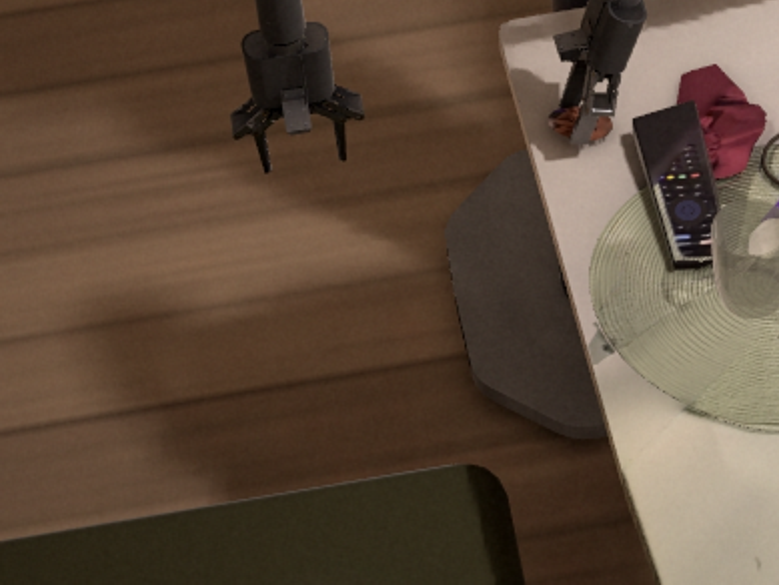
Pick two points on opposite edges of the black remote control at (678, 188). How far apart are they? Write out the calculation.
Real span ≈ 7.3 cm
Edges: (651, 195), (714, 179)
Apparent span = √((714 − 651)² + (195 − 179)²) = 65 px
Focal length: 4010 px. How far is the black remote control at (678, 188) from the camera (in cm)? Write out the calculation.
Distance from the camera = focal length × real span / apparent span = 4010 × 7.3 / 65 = 450.4 cm
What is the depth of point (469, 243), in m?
5.332
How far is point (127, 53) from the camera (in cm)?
565.4
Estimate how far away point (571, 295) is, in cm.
434.8
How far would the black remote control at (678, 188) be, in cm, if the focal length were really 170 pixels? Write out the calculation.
Distance from the camera = focal length × real span / apparent span = 170 × 7.3 / 65 = 19.1 cm
